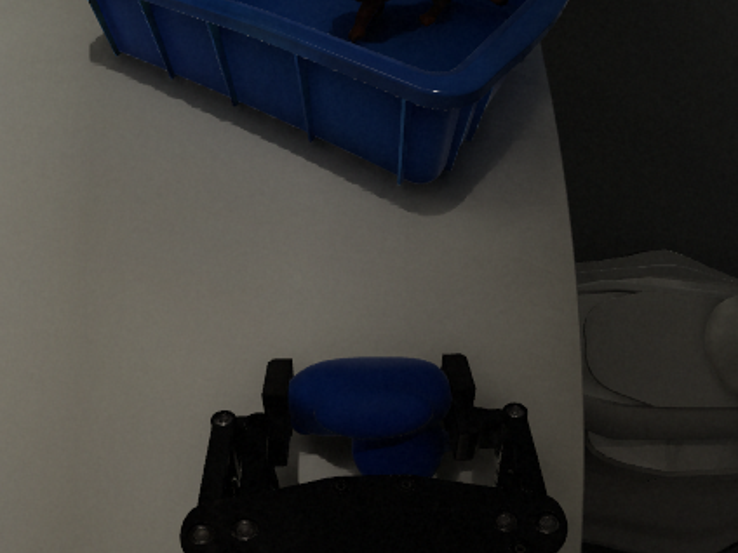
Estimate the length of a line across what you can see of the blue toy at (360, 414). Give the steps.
Actual span ≈ 4.6 cm
Endpoints: (289, 412), (443, 418)
Span in pixels = √((443 - 289)² + (418 - 412)²) = 154 px
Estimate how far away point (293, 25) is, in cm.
19.5
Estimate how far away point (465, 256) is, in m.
0.227
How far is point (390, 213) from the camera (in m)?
0.238
